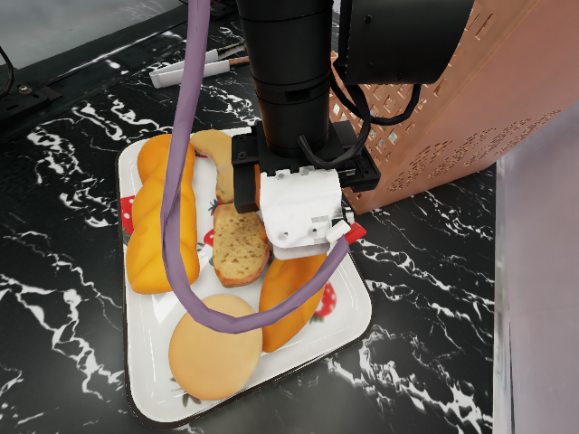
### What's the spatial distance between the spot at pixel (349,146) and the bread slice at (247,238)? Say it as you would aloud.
Sixteen centimetres.

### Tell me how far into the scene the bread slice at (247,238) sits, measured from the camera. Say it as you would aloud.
Twenty-eight centimetres.

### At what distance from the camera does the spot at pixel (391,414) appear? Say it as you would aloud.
Twenty-four centimetres.

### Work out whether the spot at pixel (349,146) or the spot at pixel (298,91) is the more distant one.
The spot at pixel (349,146).

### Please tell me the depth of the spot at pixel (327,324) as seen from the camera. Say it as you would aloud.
Twenty-seven centimetres.

